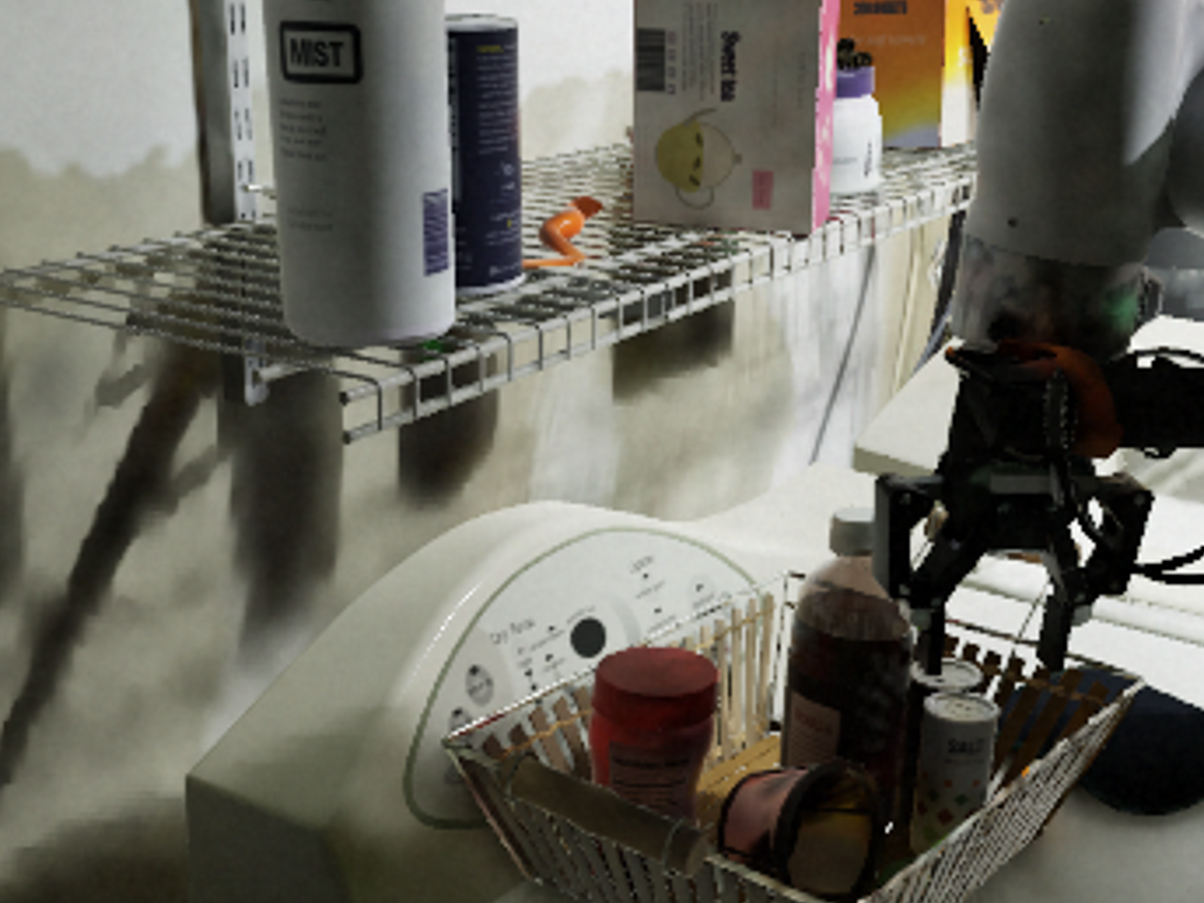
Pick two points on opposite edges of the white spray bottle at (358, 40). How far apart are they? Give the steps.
Actual span ≈ 8.1 cm
Edge pixels: (263, 44), (447, 38)
Span in pixels = √((447 - 263)² + (44 - 38)²) = 184 px
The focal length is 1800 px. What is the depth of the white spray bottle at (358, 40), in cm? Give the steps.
Distance from the camera = focal length · actual span / span in pixels = 1800 · 8.1 / 184 = 79.2 cm
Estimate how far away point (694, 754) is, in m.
0.931
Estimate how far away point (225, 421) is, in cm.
119.3
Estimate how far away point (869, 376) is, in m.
2.111
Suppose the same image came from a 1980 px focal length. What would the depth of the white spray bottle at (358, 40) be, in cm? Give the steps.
Distance from the camera = focal length · actual span / span in pixels = 1980 · 8.1 / 184 = 87.2 cm
